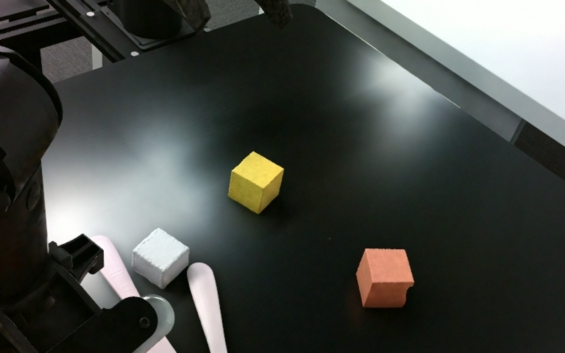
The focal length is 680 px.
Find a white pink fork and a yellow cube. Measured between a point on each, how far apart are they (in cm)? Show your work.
White pink fork: pixel (212, 324), depth ≈ 52.4 cm
Yellow cube: pixel (247, 180), depth ≈ 60.9 cm
Difference in the image plane ≈ 11.3 cm
Depth difference = 60.9 - 52.4 = 8.5 cm
Distance = √(difference in the image plane² + depth difference²) = √(11.3² + 8.5²) = 14.1 cm
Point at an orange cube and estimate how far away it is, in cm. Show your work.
Pixel: (388, 284)
Edges: (385, 249), (385, 307)
Size in pixels = 307 - 249 = 58 px
Real size ≈ 4.8 cm
Depth = focal length · real size / size in pixels = 680 · 4.8 / 58 = 56.3 cm
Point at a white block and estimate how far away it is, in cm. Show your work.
Pixel: (159, 250)
Edges: (138, 244), (180, 272)
Size in pixels = √((180 - 138)² + (272 - 244)²) = 50 px
Real size ≈ 4.2 cm
Depth = focal length · real size / size in pixels = 680 · 4.2 / 50 = 57.1 cm
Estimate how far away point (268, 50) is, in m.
0.821
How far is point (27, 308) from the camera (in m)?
0.365
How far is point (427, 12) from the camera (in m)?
0.904
